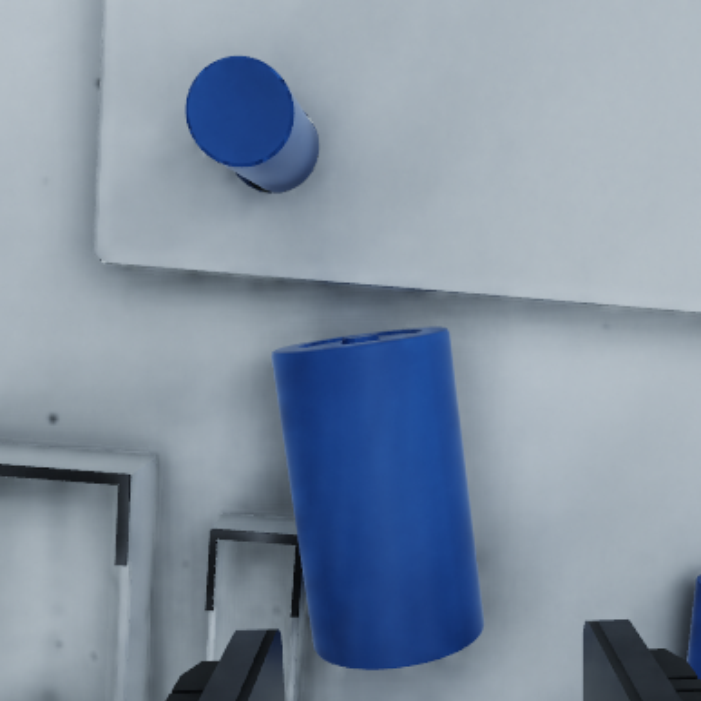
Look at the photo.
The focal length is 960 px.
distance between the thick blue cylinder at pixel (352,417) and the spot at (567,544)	6.3 centimetres
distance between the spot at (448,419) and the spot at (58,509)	8.6 centimetres
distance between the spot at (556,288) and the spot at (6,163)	11.1 centimetres
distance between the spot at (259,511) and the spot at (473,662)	5.5 centimetres
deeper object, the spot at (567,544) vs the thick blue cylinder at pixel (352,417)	the spot at (567,544)
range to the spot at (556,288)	18.0 centimetres
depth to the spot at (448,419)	17.2 centimetres
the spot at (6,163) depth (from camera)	19.8 centimetres
